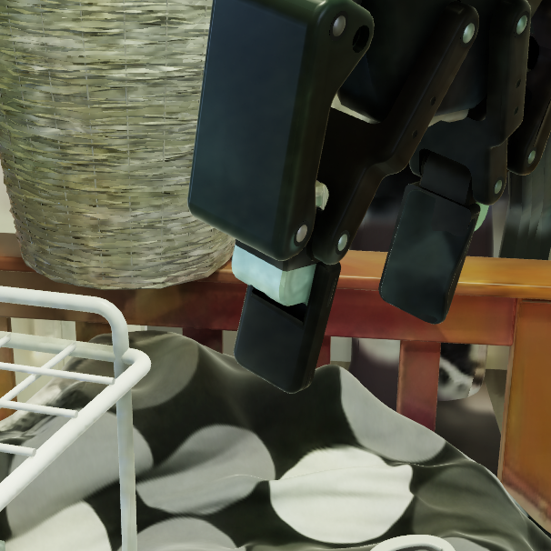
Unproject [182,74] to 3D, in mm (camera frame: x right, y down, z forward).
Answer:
(-71, -154, 933)

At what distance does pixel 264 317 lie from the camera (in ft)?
0.991

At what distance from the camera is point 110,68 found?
91.6cm

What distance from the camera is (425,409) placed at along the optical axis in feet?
3.702

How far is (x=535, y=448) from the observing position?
1114mm

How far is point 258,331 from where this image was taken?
0.998 ft

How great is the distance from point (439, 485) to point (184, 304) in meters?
0.285

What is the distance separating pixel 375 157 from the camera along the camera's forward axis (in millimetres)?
276

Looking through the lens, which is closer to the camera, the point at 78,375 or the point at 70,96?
the point at 78,375

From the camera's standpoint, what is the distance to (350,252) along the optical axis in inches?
43.51

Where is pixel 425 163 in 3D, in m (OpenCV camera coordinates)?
(0.043, -0.032, 0.348)

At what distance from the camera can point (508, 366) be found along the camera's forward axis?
3.668ft

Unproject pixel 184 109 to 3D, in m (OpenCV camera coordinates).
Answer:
(-0.071, -0.129, 0.950)

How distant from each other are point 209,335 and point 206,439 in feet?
0.543

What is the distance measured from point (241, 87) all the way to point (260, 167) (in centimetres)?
1.7

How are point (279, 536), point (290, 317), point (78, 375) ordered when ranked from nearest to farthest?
1. point (290, 317)
2. point (78, 375)
3. point (279, 536)

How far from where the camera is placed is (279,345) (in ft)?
0.988

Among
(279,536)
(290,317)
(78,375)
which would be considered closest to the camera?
(290,317)

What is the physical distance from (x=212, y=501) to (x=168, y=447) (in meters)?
0.056

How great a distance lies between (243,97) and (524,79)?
95 mm

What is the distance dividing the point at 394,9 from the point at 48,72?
0.701 meters
